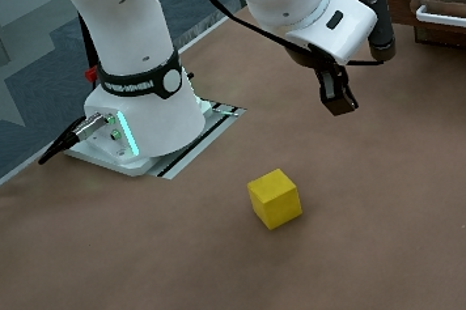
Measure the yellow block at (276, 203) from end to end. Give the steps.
Actual span ≈ 6.9 cm
Edges: (263, 175), (286, 222)
Span in the image = √((286 − 263)² + (222 − 175)²) = 52 px
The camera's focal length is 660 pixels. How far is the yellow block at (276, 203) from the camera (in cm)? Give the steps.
Depth = focal length × actual span / span in the image = 660 × 6.9 / 52 = 87.6 cm
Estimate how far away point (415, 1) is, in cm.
103.4
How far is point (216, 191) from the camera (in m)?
0.963
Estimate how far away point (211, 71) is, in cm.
127.9
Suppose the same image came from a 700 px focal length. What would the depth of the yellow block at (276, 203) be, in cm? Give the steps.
Depth = focal length × actual span / span in the image = 700 × 6.9 / 52 = 92.9 cm
